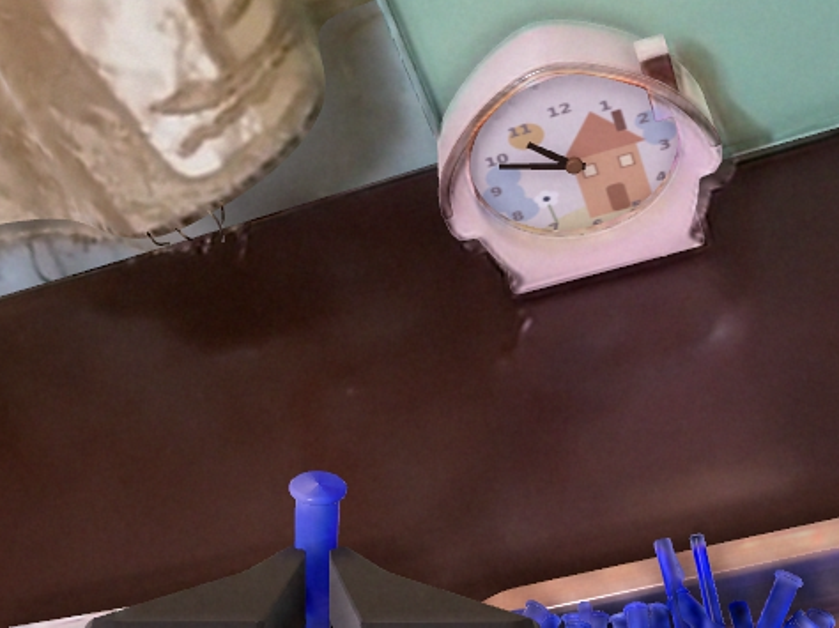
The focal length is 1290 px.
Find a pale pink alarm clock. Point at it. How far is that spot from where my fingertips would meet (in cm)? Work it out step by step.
Where the fingertips would meet: pixel (317, 582), depth ~ 21.0 cm
Pale pink alarm clock: pixel (556, 177), depth ~ 53.3 cm
Ahead = object depth - fingertip depth = 53.3 - 21.0 = 32.3 cm
Right of the fingertips ~ 9.6 cm
Down from the fingertips ~ -9.0 cm
Distance = sqrt(ahead**2 + right**2 + down**2) = sqrt(32.3**2 + 9.6**2 + (-9.0)**2) = 34.9 cm
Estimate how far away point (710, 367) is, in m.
0.51
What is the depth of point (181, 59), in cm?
53.9
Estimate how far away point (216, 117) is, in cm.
56.4
